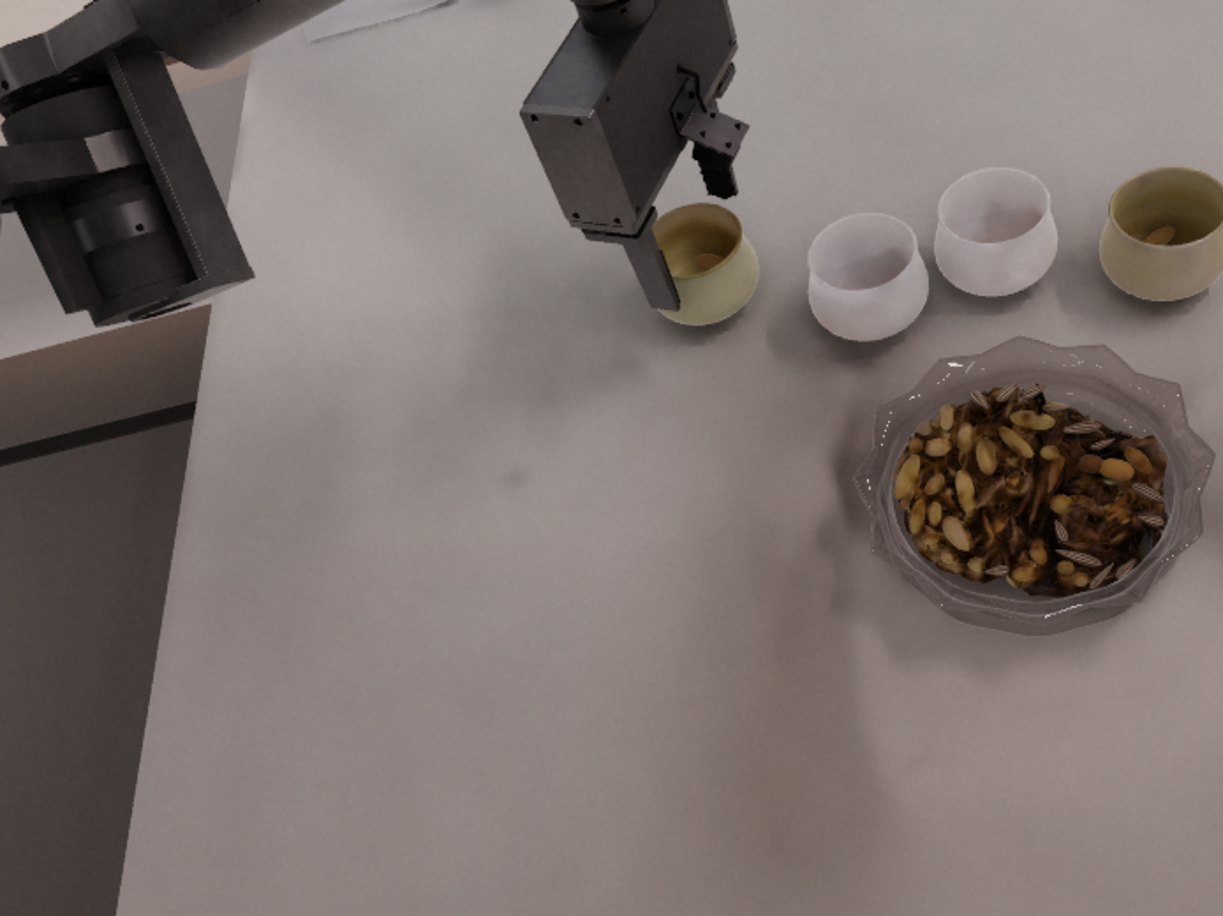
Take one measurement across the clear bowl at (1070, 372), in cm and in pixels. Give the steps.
True size ≈ 18.0 cm
Edges: (865, 458), (1203, 513)
Size in pixels = √((1203 - 865)² + (513 - 458)²) = 342 px
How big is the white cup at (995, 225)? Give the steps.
True size ≈ 8.3 cm
Edges: (995, 167), (995, 295)
Size in pixels = 295 - 167 = 128 px
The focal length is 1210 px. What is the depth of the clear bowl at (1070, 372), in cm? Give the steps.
Depth = focal length × true size / size in pixels = 1210 × 18.0 / 342 = 63.7 cm
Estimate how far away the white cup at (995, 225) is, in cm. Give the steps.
Depth = focal length × true size / size in pixels = 1210 × 8.3 / 128 = 78.5 cm
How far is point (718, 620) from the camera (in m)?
0.70
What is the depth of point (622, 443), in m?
0.79
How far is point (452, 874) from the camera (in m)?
0.65
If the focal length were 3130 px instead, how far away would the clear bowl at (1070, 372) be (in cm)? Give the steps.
Depth = focal length × true size / size in pixels = 3130 × 18.0 / 342 = 164.7 cm
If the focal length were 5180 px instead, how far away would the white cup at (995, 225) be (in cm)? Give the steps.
Depth = focal length × true size / size in pixels = 5180 × 8.3 / 128 = 335.9 cm
